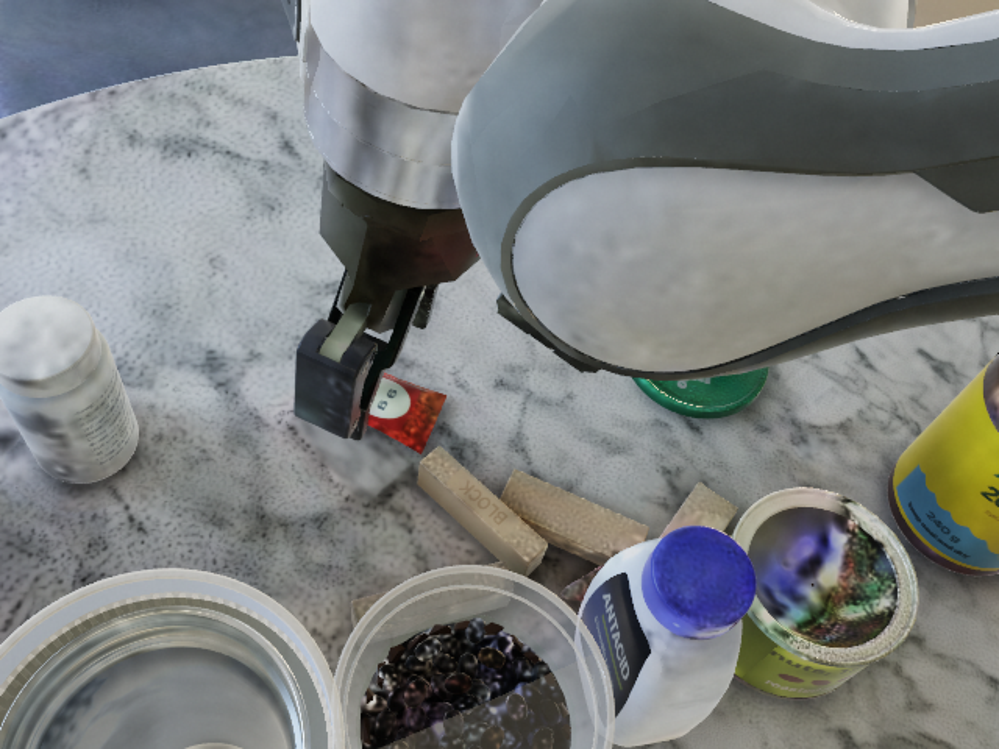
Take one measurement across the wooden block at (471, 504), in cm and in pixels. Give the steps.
True size ~ 7.7 cm
Edges: (423, 460), (538, 565)
Apparent size = sqrt((538 - 423)**2 + (565 - 460)**2) = 156 px
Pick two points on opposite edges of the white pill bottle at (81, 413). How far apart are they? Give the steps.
True size ~ 5.0 cm
Edges: (28, 445), (124, 389)
Apparent size = sqrt((124 - 28)**2 + (445 - 389)**2) = 111 px
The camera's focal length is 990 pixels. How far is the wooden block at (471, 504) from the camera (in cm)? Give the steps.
Distance from the camera = focal length * true size / apparent size = 990 * 7.7 / 156 = 48.9 cm
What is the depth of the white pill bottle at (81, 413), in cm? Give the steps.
Distance from the camera = focal length * true size / apparent size = 990 * 5.0 / 111 = 44.6 cm
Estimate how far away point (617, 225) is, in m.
0.20
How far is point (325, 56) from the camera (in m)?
0.32
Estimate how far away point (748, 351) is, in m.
0.23
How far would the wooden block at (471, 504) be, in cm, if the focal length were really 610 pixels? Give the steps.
Distance from the camera = focal length * true size / apparent size = 610 * 7.7 / 156 = 30.1 cm
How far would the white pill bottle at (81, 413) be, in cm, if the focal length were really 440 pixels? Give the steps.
Distance from the camera = focal length * true size / apparent size = 440 * 5.0 / 111 = 19.8 cm
